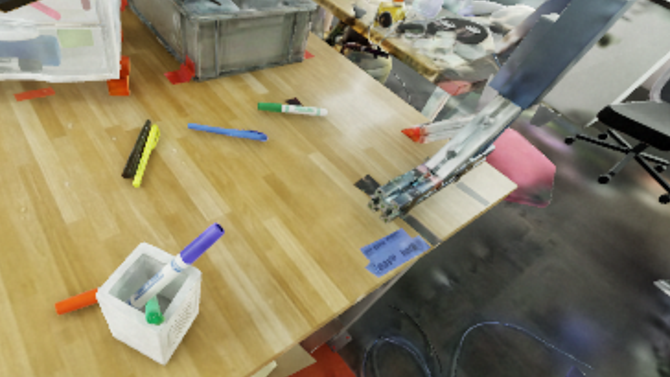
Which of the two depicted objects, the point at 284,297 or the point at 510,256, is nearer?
the point at 284,297

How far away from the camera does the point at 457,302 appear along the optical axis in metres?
1.491

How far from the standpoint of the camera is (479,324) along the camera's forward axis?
1446 millimetres

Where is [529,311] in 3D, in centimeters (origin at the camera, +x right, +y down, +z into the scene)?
(75.4, 52.6, 159.1)

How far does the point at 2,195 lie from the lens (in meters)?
0.355

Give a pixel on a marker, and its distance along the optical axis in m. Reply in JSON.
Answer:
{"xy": [173, 265], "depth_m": 0.274}

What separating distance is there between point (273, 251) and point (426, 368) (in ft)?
3.385

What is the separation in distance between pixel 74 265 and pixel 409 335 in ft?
3.959

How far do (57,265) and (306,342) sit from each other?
0.784m

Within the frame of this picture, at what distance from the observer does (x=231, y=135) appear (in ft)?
1.886

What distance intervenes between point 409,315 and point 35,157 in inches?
50.97

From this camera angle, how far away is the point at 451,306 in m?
1.467

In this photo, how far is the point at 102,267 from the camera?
345 millimetres

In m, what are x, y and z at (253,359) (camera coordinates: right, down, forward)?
(-0.093, 0.188, 0.343)

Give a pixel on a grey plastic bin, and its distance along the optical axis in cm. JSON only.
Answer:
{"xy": [273, 43], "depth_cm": 75.1}

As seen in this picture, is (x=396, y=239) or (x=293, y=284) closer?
(x=293, y=284)

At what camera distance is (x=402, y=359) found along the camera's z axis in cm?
122.5

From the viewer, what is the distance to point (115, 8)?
0.604m

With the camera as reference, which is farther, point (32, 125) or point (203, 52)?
point (203, 52)
